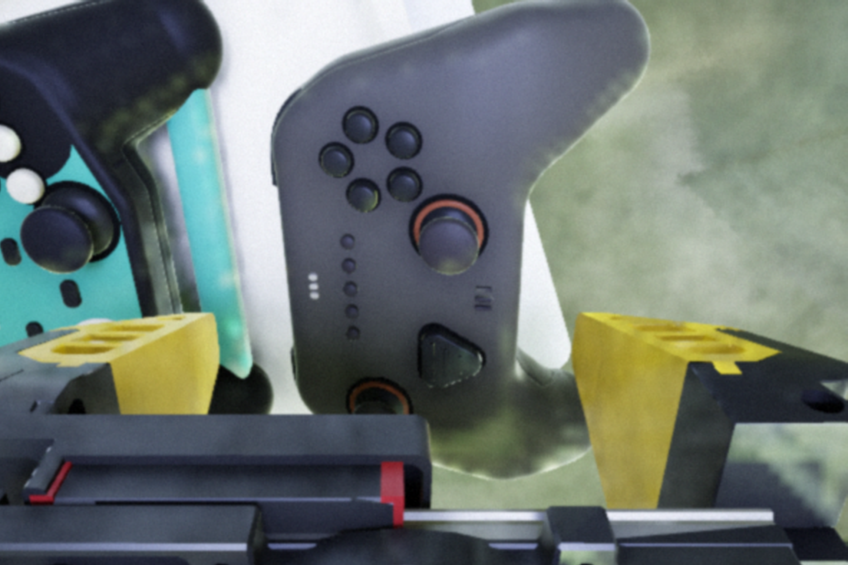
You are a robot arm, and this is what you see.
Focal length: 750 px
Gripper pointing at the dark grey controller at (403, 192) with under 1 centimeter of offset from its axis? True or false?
false
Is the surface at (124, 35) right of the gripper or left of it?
left
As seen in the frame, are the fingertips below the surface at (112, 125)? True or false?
true
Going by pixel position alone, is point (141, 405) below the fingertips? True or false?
true
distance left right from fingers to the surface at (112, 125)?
3.0 inches to the left
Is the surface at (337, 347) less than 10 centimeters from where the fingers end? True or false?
true
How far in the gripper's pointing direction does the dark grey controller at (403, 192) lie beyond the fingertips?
1.1 inches
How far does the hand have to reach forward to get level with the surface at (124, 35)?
1.8 inches
